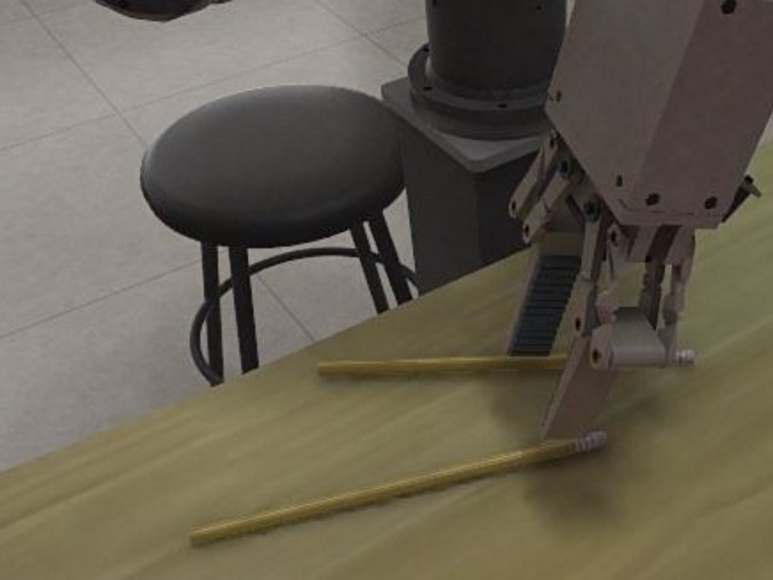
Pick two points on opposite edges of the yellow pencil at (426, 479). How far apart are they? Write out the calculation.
Real size ≈ 18.9 cm
Edge pixels: (189, 536), (606, 437)
Size in pixels = √((606 − 189)² + (536 − 437)²) = 429 px
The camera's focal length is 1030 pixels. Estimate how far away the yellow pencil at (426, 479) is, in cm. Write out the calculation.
Depth = focal length × real size ÷ size in pixels = 1030 × 18.9 ÷ 429 = 45.4 cm
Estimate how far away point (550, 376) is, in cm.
51.6
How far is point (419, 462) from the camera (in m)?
0.477
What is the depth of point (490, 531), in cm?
44.7
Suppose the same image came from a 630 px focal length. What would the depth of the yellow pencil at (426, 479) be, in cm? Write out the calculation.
Depth = focal length × real size ÷ size in pixels = 630 × 18.9 ÷ 429 = 27.8 cm
